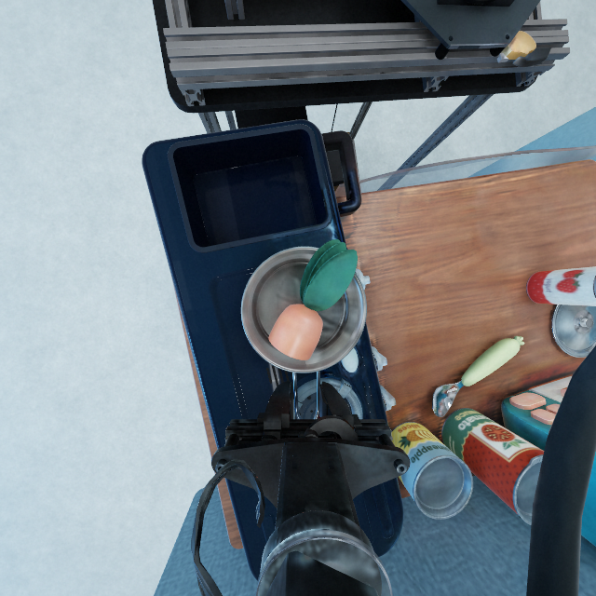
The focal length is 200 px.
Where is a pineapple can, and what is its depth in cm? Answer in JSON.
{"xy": [439, 480], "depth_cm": 21.0}
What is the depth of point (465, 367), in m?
0.265
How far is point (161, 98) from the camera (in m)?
0.851
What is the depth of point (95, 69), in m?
0.822
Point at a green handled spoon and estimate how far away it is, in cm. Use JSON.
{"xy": [501, 347], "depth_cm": 25.3}
